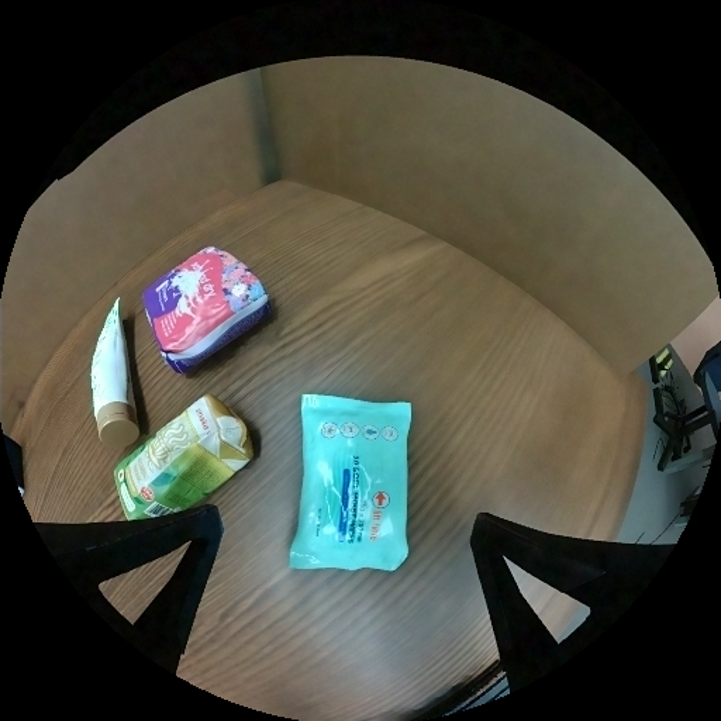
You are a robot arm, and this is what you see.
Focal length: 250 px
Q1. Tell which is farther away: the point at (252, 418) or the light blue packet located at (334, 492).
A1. the point at (252, 418)

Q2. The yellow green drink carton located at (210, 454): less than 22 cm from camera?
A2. yes

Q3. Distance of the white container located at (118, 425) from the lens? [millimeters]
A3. Roughly 150 mm from the viewpoint.

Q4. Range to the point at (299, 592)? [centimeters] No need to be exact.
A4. 13 cm.

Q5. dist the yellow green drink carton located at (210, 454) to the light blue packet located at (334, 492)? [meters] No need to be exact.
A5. I'd say 0.10 m.

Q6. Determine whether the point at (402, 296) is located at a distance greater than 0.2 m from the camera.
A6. yes

